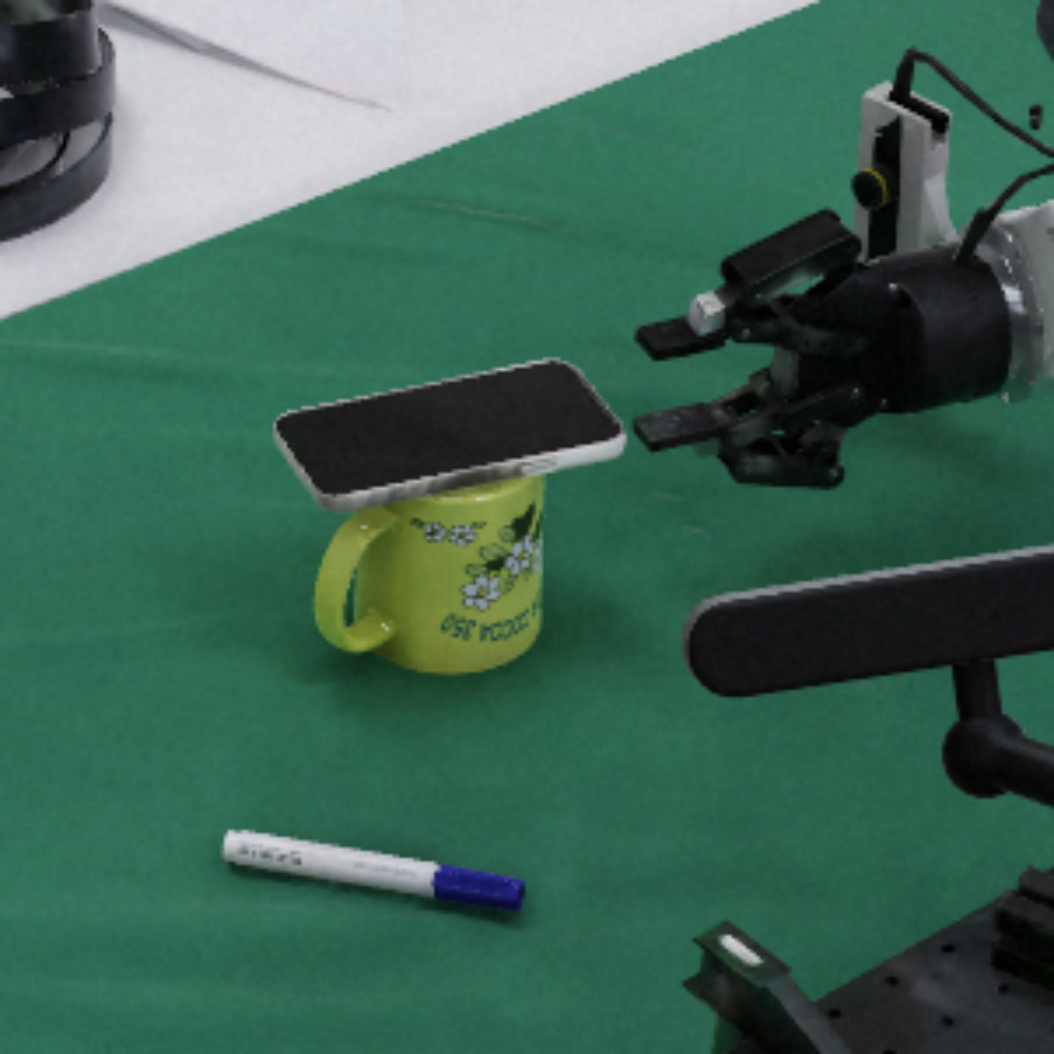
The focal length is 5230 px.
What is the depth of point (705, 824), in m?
2.29
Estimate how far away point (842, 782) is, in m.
2.32
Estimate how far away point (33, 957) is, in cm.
219.0
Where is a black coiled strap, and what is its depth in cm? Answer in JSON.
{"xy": [33, 211], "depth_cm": 269.2}
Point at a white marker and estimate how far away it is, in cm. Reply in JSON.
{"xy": [397, 873], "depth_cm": 223.6}
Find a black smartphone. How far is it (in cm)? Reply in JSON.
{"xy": [548, 414], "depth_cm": 235.6}
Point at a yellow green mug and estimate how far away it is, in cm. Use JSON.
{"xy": [477, 579], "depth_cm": 234.3}
